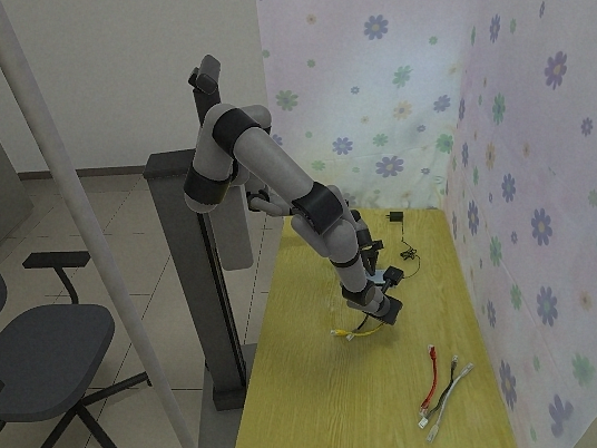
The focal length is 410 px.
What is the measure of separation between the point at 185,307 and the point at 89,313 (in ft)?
2.262

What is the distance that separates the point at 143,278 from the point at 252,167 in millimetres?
1989

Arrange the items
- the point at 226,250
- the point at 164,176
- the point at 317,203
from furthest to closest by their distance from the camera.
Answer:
the point at 226,250 > the point at 164,176 > the point at 317,203

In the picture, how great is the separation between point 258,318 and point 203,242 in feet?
3.791

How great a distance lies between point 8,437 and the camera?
174.9 centimetres

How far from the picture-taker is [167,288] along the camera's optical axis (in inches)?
95.54

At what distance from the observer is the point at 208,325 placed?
132.9 centimetres

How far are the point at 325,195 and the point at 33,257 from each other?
1.437 m

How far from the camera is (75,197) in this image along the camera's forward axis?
1.235 ft

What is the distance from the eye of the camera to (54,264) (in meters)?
1.591

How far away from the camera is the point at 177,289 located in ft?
7.918

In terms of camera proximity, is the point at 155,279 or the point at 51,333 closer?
the point at 51,333

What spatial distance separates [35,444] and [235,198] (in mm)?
1556

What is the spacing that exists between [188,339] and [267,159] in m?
1.610

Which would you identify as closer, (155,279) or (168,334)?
(168,334)

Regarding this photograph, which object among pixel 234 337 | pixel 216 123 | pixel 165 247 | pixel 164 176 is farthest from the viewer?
pixel 165 247

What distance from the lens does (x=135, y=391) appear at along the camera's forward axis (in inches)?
74.42

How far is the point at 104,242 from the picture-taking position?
1.371 ft

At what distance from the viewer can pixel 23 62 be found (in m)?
0.309

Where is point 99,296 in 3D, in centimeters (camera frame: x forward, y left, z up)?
(240.5, 118.5, -43.5)

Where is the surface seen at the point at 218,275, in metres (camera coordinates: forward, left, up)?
(1.233, 0.240, -0.156)

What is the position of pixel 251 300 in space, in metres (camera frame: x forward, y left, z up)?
(2.303, 0.265, -0.426)

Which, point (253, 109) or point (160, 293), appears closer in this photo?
point (253, 109)
